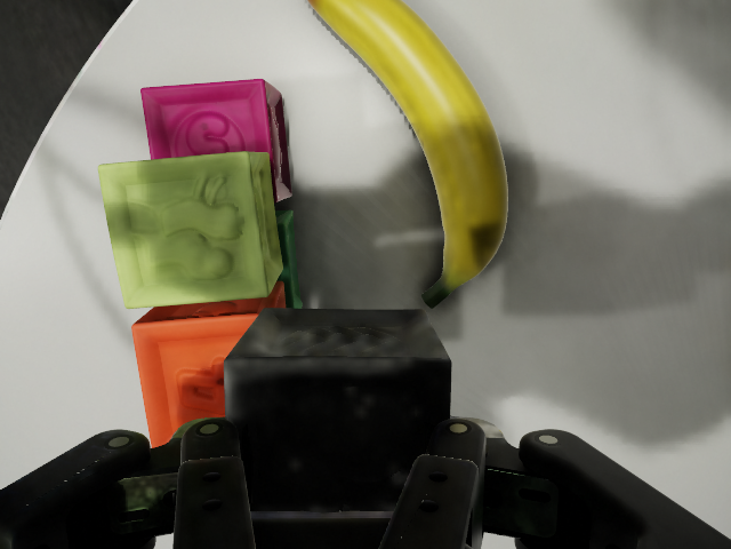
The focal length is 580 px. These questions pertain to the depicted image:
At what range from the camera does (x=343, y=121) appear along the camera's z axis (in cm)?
30.8

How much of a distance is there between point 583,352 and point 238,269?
21.2cm

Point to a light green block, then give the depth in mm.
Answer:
[206, 248], 215 mm

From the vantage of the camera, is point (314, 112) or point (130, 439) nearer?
point (130, 439)

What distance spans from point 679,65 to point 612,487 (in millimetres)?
270

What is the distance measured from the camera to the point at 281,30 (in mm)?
299

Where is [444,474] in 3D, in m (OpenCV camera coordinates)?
(0.014, 0.036, 0.105)

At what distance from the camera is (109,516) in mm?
123

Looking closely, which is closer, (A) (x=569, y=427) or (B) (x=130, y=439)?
(B) (x=130, y=439)

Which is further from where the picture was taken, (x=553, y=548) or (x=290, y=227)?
(x=290, y=227)

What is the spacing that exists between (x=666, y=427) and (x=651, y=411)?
0.046 feet

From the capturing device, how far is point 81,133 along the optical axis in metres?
0.31

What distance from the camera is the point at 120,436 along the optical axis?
5.08 inches

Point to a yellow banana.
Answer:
(458,175)

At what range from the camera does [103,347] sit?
0.33 meters

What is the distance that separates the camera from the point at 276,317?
7.30 inches

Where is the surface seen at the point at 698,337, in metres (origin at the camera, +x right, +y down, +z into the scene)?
(0.189, 0.036, 0.332)

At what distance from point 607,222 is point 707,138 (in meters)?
0.07

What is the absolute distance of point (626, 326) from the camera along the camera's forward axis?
33.0 cm
